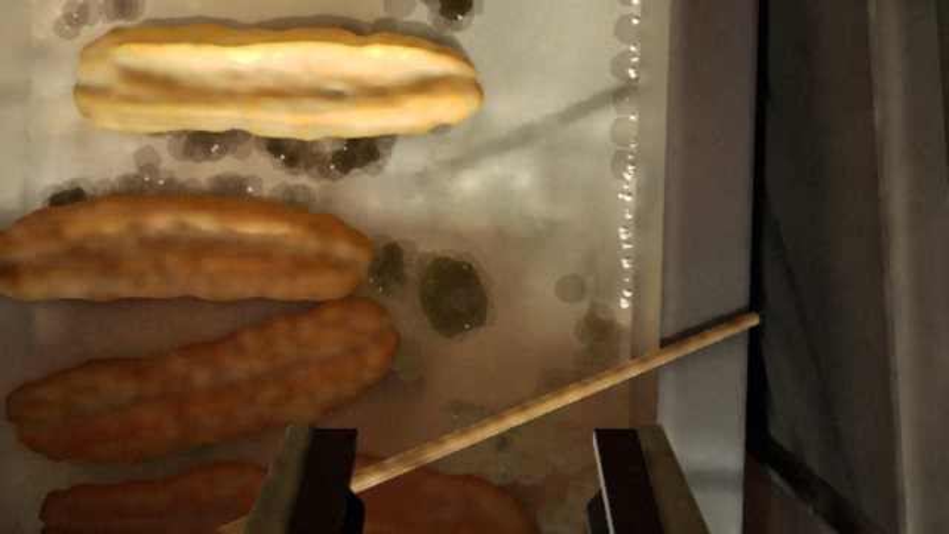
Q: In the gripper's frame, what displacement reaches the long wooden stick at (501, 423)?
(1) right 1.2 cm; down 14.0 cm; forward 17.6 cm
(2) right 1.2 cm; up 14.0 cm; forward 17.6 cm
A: 1
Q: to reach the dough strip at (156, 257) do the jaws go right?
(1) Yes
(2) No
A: 2
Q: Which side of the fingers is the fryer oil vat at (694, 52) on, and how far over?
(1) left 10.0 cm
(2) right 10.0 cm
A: 2
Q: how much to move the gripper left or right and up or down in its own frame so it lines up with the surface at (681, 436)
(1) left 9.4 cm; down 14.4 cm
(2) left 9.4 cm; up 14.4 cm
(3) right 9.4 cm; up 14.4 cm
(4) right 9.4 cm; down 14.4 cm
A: 4
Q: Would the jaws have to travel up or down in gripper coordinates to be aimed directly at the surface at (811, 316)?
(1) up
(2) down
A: 2
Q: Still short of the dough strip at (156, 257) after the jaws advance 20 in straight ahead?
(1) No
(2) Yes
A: 1
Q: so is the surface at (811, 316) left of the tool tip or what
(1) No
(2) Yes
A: 1
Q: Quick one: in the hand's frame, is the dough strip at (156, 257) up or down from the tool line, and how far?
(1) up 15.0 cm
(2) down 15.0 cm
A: 2
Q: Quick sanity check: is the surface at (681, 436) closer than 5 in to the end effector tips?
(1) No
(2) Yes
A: 1
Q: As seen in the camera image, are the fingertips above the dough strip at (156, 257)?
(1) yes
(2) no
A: 2
